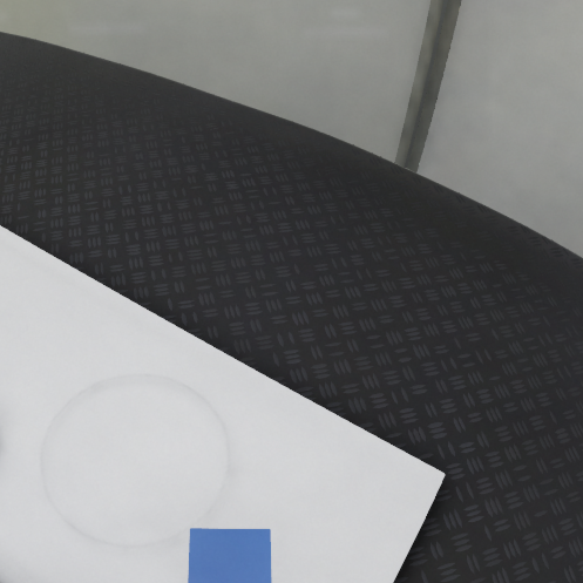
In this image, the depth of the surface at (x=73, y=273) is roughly 0.219 m.
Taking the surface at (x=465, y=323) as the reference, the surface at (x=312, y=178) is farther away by 0.051 m.
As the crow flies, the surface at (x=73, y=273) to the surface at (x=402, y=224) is 0.153 m.
